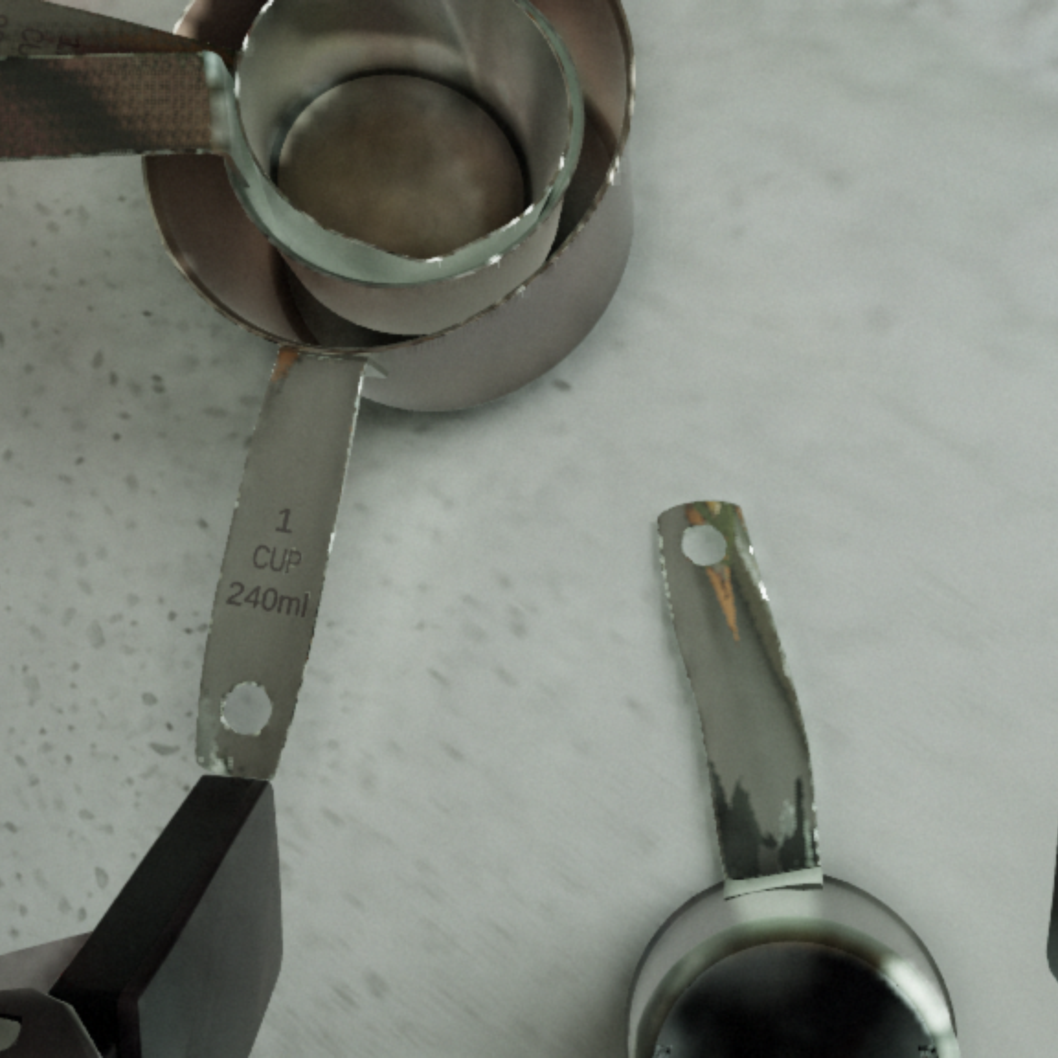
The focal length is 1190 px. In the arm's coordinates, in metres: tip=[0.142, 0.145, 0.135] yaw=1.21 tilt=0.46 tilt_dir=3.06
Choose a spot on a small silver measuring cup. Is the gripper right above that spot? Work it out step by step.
Small silver measuring cup: at (777, 908)
Where the gripper would land: (695, 805)
Error right in the picture ≈ 0.013 m
Error up in the picture ≈ -0.015 m
Picture right, in the arm's axes = (cos(yaw), sin(yaw)) = (cos(1.21), sin(1.21)) = (0.353, 0.936)
Picture up, in the arm's axes = (-sin(yaw), cos(yaw)) = (-0.936, 0.353)
Move = error right · picture right + error up · picture up = 0.013 · (0.353, 0.936) + (-0.015) · (-0.936, 0.353) = (0.019, 0.007) m
Target = tip + move = (0.142, 0.145) + (0.019, 0.007) = (0.161, 0.152) m
Length of the move = √(0.019² + 0.007²) = 0.02025 m
Lined up (within 0.02 m)? 0.02025 ≥ 0.02, so no
